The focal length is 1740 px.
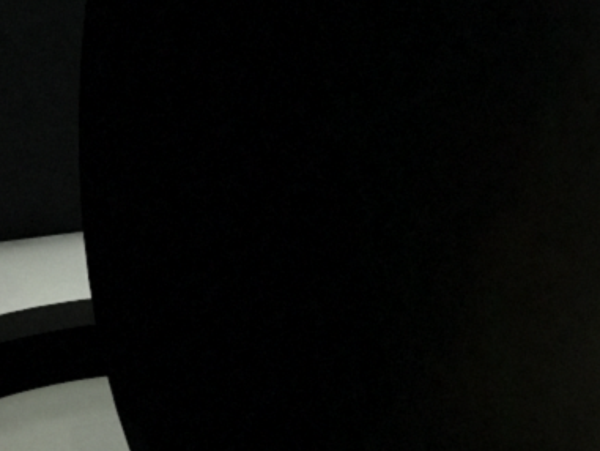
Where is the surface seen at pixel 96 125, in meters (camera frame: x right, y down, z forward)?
(-0.016, -0.008, 0.136)

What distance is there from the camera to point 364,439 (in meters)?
0.169

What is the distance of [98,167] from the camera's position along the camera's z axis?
5.36 inches

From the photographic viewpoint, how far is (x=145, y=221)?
0.139 metres

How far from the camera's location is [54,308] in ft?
0.971

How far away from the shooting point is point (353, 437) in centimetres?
16.7

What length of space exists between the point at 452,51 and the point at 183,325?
0.046 metres

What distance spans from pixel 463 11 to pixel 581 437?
0.205 ft

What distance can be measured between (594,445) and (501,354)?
3.2 centimetres

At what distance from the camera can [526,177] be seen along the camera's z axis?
7.46 inches

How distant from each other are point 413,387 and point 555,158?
35 millimetres

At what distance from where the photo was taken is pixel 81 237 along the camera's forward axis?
0.704m

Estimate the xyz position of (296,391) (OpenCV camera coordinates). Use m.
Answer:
(0.000, 0.015, 0.158)

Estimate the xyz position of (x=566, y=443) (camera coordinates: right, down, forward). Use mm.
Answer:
(32, 26, 208)

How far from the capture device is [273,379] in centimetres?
15.5

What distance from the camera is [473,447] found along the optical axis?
18.7 centimetres
